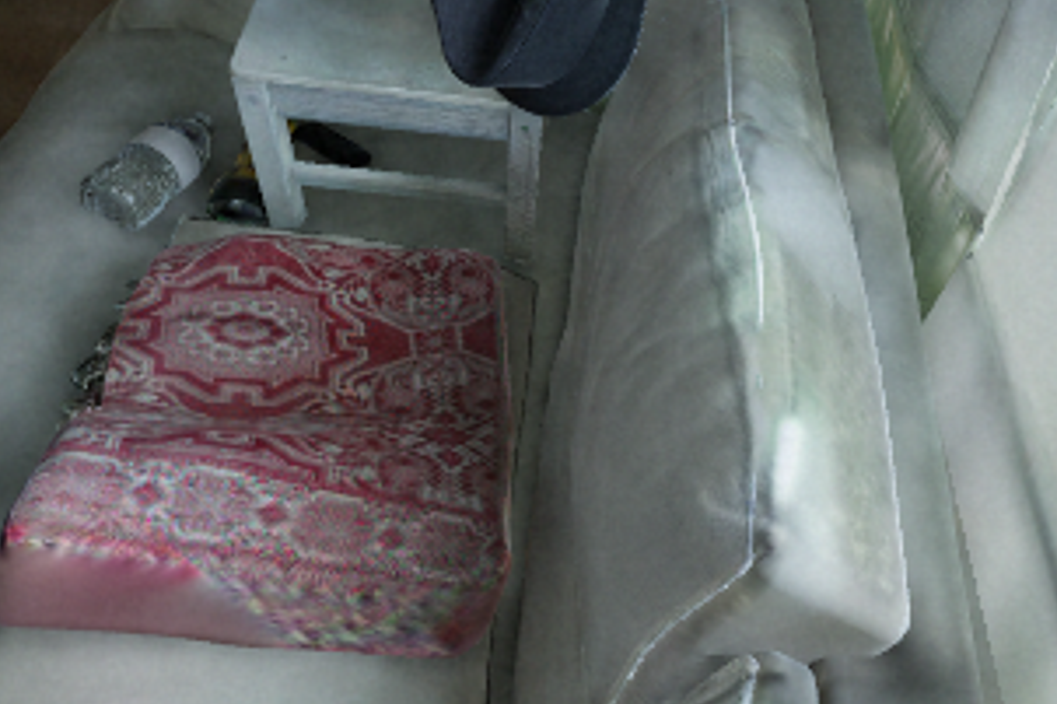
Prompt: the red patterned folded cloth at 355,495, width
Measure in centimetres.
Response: 34.3

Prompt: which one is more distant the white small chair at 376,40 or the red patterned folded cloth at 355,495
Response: white small chair

